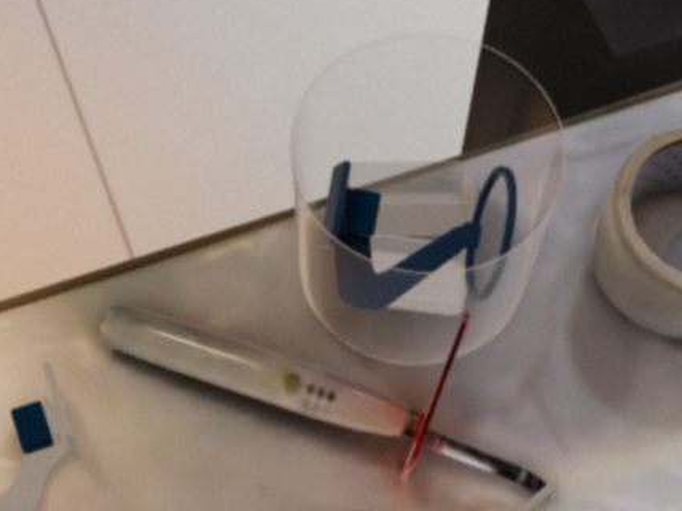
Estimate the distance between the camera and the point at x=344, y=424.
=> Approx. 594mm
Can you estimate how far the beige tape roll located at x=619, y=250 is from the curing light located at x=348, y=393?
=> Approx. 144mm
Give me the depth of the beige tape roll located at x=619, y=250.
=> Approx. 615mm
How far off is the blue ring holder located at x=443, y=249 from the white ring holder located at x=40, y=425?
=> Approx. 200mm
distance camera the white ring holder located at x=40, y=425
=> Approx. 600mm
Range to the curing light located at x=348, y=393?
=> Approx. 591mm
